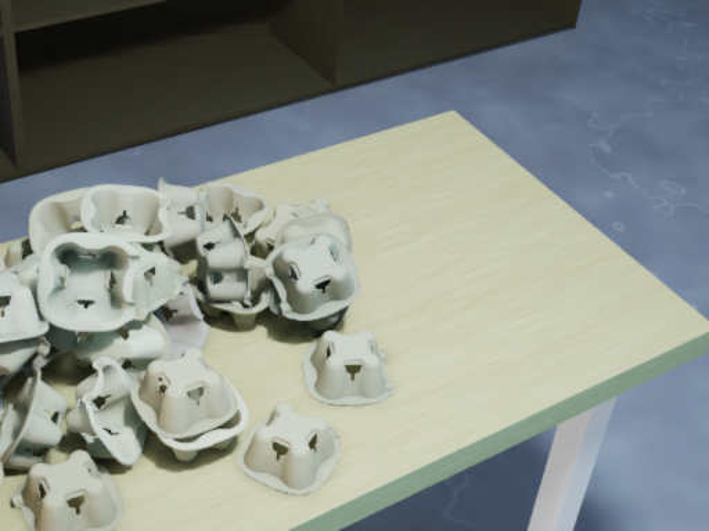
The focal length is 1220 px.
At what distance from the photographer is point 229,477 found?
1351 mm

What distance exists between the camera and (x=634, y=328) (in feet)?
5.273

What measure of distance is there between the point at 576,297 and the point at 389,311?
261 millimetres

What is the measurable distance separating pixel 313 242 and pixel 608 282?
0.449 metres

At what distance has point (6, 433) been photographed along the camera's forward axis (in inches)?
53.31

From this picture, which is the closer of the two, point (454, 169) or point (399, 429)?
point (399, 429)

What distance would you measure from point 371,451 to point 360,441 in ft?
0.062

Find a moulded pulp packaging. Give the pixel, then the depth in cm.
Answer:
(97, 206), 148.4 cm

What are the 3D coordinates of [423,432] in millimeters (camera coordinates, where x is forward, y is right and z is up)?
(1430, 80, -196)

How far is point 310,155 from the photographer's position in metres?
1.845

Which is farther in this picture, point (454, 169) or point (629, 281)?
point (454, 169)

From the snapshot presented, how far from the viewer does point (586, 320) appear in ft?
5.286

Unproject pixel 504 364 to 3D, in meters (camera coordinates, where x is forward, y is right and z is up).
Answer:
(1.532, 0.189, -0.124)

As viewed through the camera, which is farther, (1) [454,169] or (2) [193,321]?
(1) [454,169]

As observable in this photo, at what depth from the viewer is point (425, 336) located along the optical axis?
1558 mm

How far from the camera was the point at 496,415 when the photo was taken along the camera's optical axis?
146.2 cm

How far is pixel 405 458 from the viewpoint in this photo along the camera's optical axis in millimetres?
1396

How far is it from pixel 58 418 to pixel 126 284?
0.535ft
